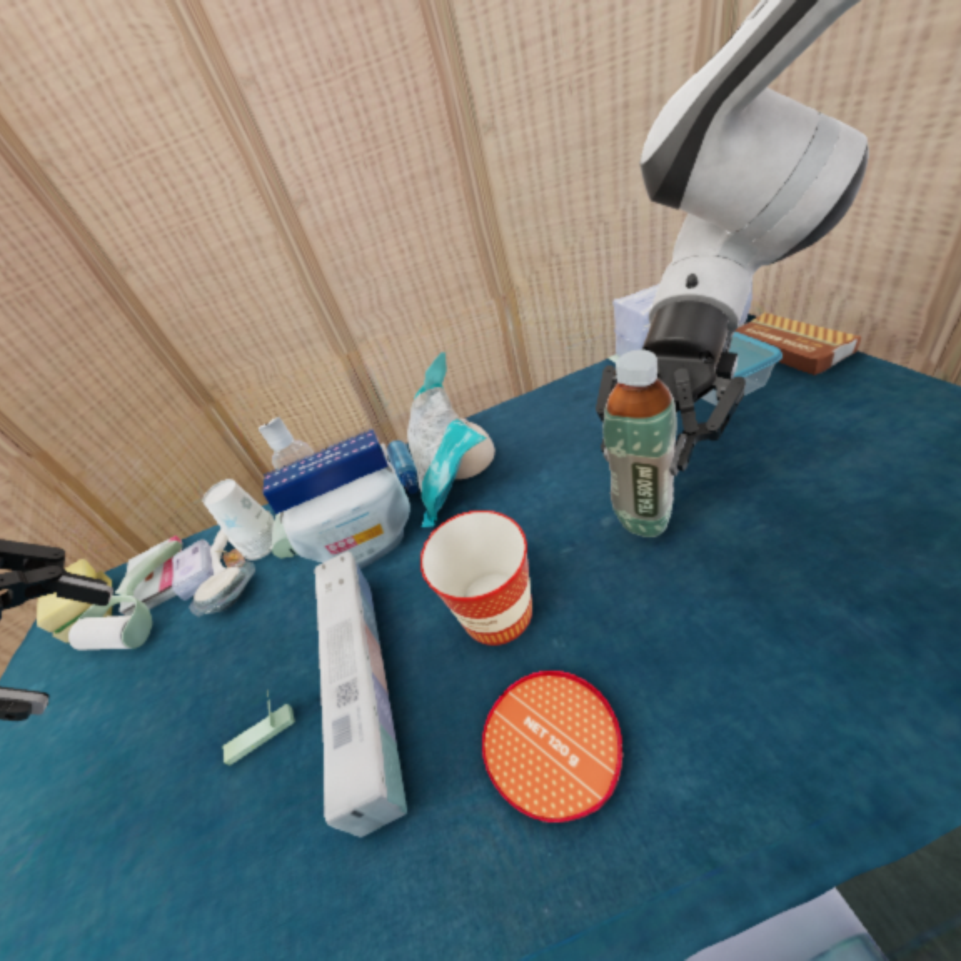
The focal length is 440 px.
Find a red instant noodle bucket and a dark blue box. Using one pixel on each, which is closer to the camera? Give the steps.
Red instant noodle bucket: at (499, 594), depth ≈ 40.5 cm
Dark blue box: at (292, 481), depth ≈ 54.8 cm
Comparison: 40.5 < 54.8
Closer to the camera: red instant noodle bucket
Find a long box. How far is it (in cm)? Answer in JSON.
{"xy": [349, 805], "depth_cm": 33.9}
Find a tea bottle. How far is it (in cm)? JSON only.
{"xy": [633, 479], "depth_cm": 43.4}
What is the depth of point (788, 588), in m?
0.435
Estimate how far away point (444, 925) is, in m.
0.328
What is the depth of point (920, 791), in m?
0.308
